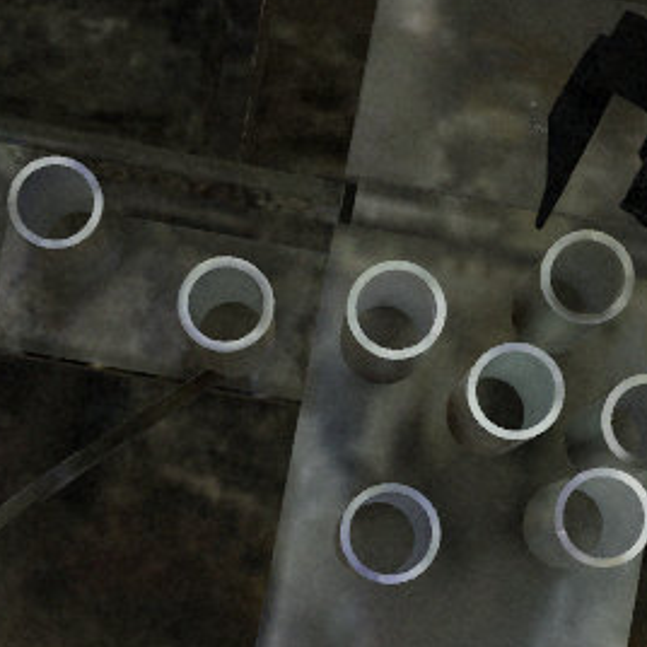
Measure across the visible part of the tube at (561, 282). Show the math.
True span: about 4.2 cm
Endpoints: (539, 260), (603, 324)
Span in pixels = sqrt((603 - 539)^2 + (324 - 260)^2) = 91 px
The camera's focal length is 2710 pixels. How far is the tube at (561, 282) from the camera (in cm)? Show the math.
Distance = focal length * true span / span in pixels = 2710 * 4.2 / 91 = 125.1 cm
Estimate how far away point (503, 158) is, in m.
1.446
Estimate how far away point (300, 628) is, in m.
1.389
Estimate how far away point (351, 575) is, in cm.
139.5
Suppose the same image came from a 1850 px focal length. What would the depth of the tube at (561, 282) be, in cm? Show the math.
Distance = focal length * true span / span in pixels = 1850 * 4.2 / 91 = 85.4 cm
